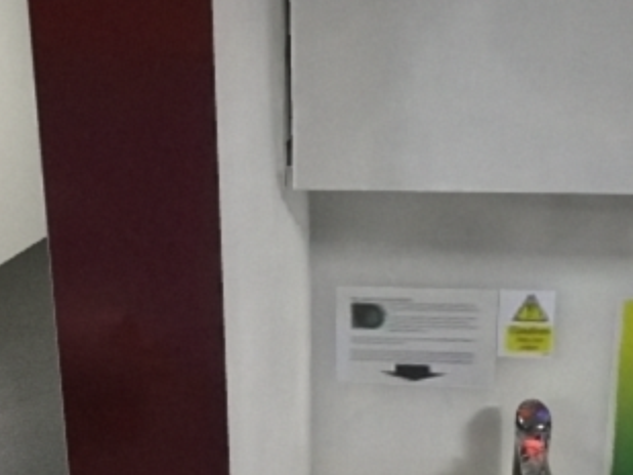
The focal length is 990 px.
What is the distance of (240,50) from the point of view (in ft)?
2.954

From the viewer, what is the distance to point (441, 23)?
1.040 metres

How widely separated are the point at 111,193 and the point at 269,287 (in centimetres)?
29.6

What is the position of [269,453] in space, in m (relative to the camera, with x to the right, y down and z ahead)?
(-0.053, 0.242, 1.098)

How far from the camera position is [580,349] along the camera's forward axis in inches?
55.58

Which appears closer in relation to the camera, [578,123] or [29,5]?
[29,5]

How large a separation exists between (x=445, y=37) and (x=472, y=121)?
9.0 centimetres

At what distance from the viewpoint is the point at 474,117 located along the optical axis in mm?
1056

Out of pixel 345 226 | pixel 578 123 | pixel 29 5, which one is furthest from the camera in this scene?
pixel 345 226

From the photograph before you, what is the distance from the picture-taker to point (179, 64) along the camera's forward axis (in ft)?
2.604

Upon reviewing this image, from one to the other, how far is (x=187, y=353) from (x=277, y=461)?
0.354 meters

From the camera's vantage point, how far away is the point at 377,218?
1.402m

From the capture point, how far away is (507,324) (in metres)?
1.415

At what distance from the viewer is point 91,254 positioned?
2.759ft

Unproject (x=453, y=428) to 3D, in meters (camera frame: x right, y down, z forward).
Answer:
(0.197, 0.280, 1.462)

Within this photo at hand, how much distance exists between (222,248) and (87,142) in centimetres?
14.5

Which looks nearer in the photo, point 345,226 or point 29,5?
point 29,5

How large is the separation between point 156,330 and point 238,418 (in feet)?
0.427

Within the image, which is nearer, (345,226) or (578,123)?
(578,123)

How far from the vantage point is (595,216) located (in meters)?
1.367

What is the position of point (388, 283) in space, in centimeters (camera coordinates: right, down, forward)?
(9.9, 6.6, 142.2)

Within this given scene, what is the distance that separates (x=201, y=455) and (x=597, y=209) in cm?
71.8

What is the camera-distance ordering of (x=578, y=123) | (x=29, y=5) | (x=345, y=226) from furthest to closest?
1. (x=345, y=226)
2. (x=578, y=123)
3. (x=29, y=5)
